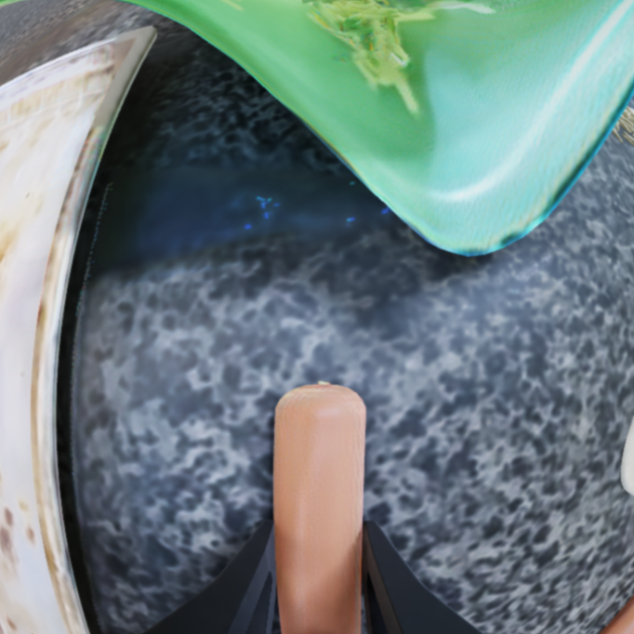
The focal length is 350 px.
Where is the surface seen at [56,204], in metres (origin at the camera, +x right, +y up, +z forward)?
(-0.110, 0.047, 0.112)

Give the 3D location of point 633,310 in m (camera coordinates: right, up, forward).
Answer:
(0.131, 0.002, 0.101)

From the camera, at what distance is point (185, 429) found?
0.097 m

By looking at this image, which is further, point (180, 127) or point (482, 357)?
point (180, 127)

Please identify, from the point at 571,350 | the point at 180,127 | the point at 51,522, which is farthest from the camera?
the point at 180,127

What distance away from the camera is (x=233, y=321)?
0.104m

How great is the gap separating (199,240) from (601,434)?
161mm

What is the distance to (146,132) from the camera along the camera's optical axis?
0.121 meters

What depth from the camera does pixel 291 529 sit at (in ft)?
0.256

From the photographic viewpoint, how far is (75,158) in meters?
0.117

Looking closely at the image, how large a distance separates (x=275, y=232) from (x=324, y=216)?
17mm

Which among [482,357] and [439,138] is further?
[482,357]

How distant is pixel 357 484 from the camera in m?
0.083

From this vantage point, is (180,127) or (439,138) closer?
(439,138)

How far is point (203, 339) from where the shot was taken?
10.3cm

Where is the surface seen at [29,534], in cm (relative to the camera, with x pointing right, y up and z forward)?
(-11.5, -8.6, 8.4)

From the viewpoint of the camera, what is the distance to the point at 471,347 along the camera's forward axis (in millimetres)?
100

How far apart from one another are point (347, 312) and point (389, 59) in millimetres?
78

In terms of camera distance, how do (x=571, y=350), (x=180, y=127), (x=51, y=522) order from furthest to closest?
(x=180, y=127) → (x=571, y=350) → (x=51, y=522)

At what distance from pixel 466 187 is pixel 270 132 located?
8.6 cm

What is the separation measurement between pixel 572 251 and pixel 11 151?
275 mm

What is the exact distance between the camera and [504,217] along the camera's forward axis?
54 mm
